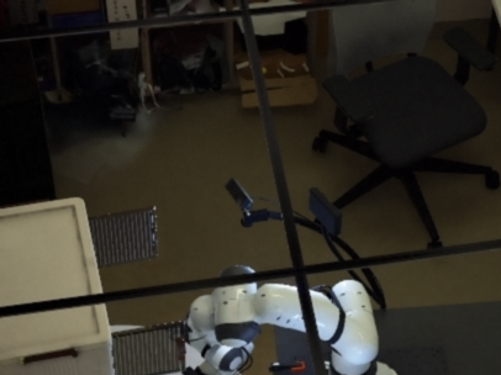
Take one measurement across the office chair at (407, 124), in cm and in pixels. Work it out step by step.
Physical span ≈ 57.3 cm
Edge pixels: (337, 127), (487, 122)
Apparent span = √((487 - 337)² + (127 - 122)²) = 150 px
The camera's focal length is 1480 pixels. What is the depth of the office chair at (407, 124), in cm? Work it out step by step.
Depth = focal length · physical span / apparent span = 1480 · 57.3 / 150 = 565.4 cm
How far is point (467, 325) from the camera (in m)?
4.473
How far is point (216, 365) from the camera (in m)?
4.205
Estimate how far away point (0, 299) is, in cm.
362.6
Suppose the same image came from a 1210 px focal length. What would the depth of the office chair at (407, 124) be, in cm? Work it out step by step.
Depth = focal length · physical span / apparent span = 1210 · 57.3 / 150 = 462.2 cm
